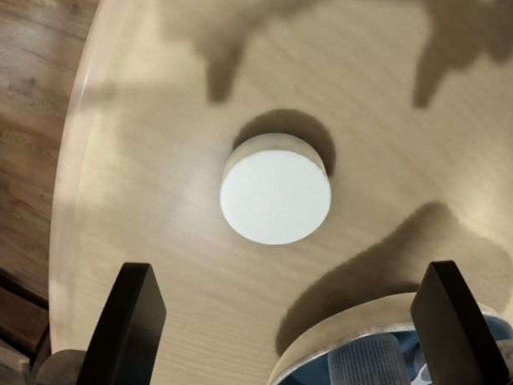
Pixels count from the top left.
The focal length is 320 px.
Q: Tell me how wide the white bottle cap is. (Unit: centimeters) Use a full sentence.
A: The real width of the white bottle cap is roughly 4.2 centimeters.
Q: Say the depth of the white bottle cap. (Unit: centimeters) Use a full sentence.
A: Along the camera's viewing axis, the white bottle cap is 12.3 centimeters out.
